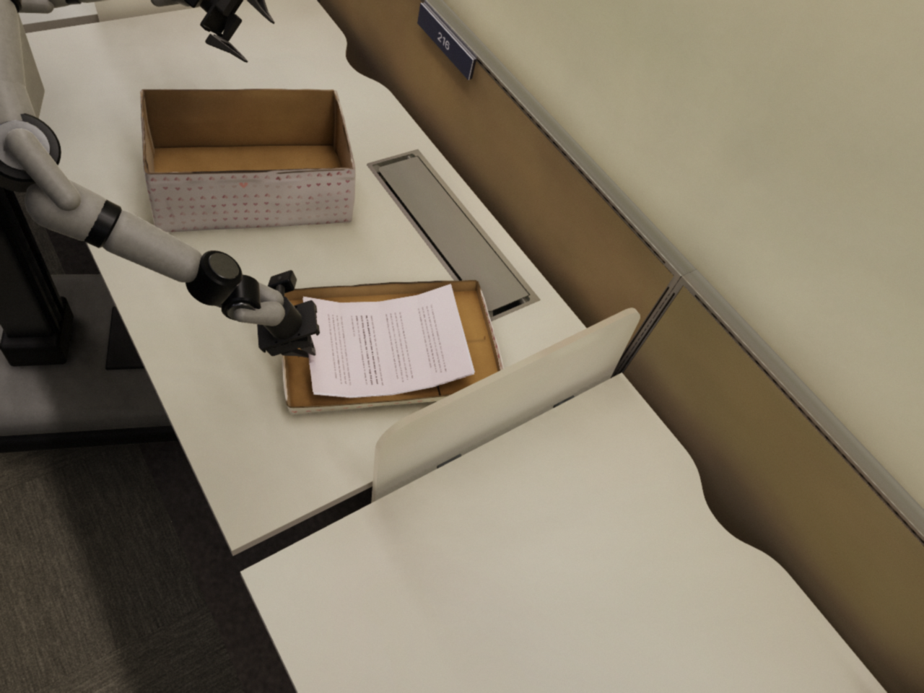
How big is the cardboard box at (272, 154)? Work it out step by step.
Real size: about 41.6 cm
Endpoints: (143, 161), (351, 151)
Size in the image = sqrt((351 - 143)^2 + (161 - 151)^2) = 208 px
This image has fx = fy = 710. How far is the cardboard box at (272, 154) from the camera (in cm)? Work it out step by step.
Distance = focal length * real size / size in the image = 710 * 41.6 / 208 = 142.0 cm
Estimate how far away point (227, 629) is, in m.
1.703
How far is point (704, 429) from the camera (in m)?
1.324
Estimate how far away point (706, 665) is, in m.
1.122
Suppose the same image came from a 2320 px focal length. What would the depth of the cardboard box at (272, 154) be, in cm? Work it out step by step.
Distance = focal length * real size / size in the image = 2320 * 41.6 / 208 = 464.0 cm
